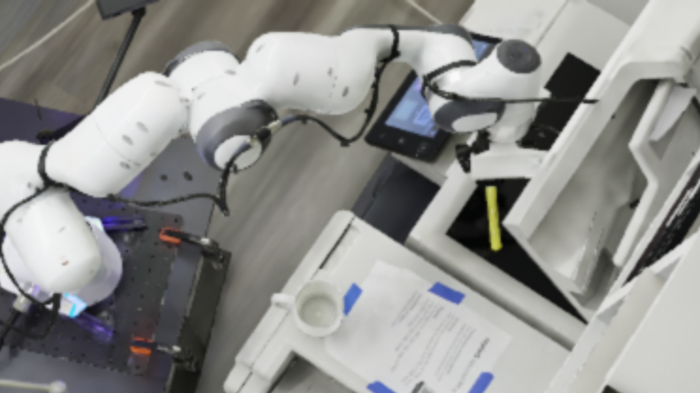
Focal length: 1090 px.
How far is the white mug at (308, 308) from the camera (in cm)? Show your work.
Real size ≈ 9.4 cm
Edges: (295, 323), (331, 283)
Apparent size = sqrt((331 - 295)^2 + (323 - 283)^2) = 54 px
Depth = focal length * real size / apparent size = 1090 * 9.4 / 54 = 189.7 cm
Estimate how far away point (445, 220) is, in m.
2.02
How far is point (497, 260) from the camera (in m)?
2.00
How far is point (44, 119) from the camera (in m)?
2.10
